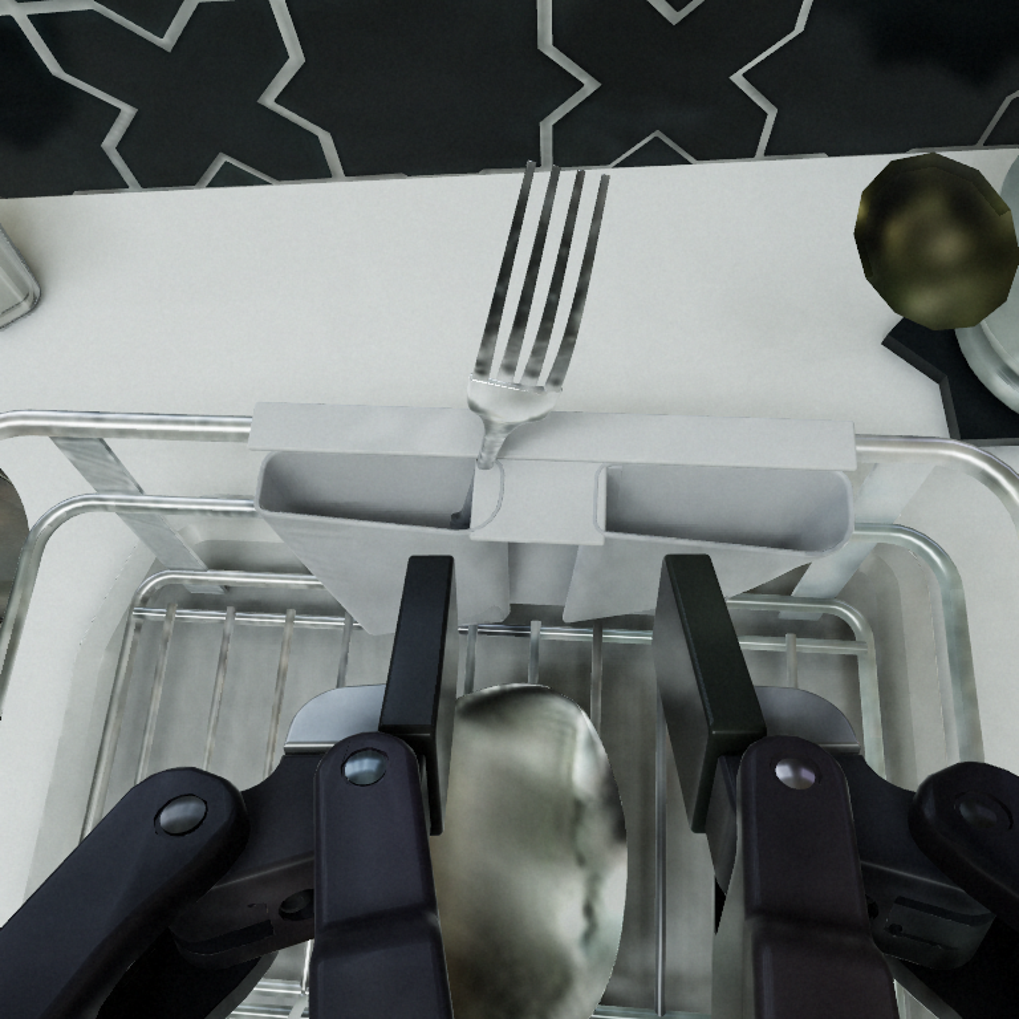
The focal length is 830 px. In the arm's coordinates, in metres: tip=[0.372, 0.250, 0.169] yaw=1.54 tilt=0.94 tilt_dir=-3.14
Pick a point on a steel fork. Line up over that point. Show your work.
Steel fork: pixel (516, 410)
Going straight down, the gripper lands at: (556, 704)
Gap right in the image ~ -0.008 m
Gap up in the image ~ 0.052 m
Image right, in the arm's axes = (cos(yaw), sin(yaw)) = (cos(1.54), sin(1.54)) = (0.031, 1.000)
Image up, in the arm's axes = (-sin(yaw), cos(yaw)) = (-1.000, 0.031)
Move = gap right * image right + gap up * image up = -0.008 * (0.031, 1.000) + 0.052 * (-1.000, 0.031) = (-0.052, -0.006) m
Target = tip + move = (0.372, 0.250) + (-0.052, -0.006) = (0.320, 0.244) m
Length of the move = sqrt((-0.052)**2 + (-0.006)**2) = 0.052 m
Lined up already (within 0.02 m)? 0.052 >= 0.02, so no
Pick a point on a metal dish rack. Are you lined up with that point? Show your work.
Metal dish rack: pixel (159, 539)
Going straight down, the gripper lands at: (556, 704)
Gap right in the image ~ -0.145 m
Gap up in the image ~ 0.061 m
Image right, in the arm's axes = (cos(yaw), sin(yaw)) = (cos(1.54), sin(1.54)) = (0.031, 1.000)
Image up, in the arm's axes = (-sin(yaw), cos(yaw)) = (-1.000, 0.031)
Move = gap right * image right + gap up * image up = -0.145 * (0.031, 1.000) + 0.061 * (-1.000, 0.031) = (-0.065, -0.143) m
Target = tip + move = (0.372, 0.250) + (-0.065, -0.143) = (0.307, 0.107) m
Length of the move = sqrt((-0.065)**2 + (-0.143)**2) = 0.157 m
Lined up (within 0.02 m)? 0.157 >= 0.02, so no
